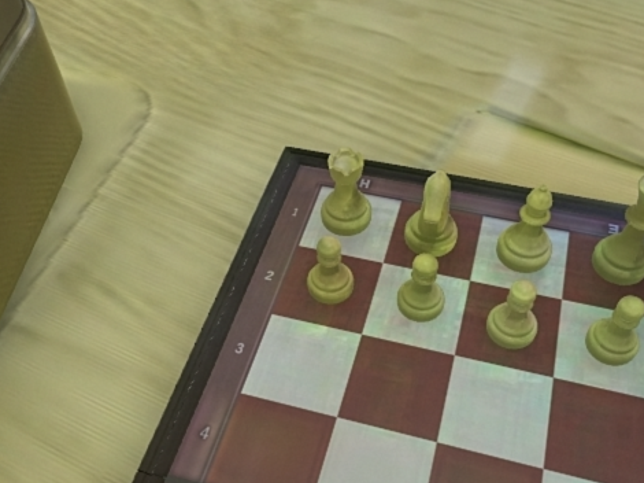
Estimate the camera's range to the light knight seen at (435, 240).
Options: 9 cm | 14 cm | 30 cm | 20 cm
20 cm
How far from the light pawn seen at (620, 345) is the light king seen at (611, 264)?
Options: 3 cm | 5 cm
3 cm
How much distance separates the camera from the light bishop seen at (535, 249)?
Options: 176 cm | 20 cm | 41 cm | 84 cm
20 cm
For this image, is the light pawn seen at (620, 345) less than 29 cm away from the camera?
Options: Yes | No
Yes
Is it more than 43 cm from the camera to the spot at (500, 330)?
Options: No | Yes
No
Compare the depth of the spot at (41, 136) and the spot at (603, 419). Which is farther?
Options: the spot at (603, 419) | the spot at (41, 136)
the spot at (41, 136)
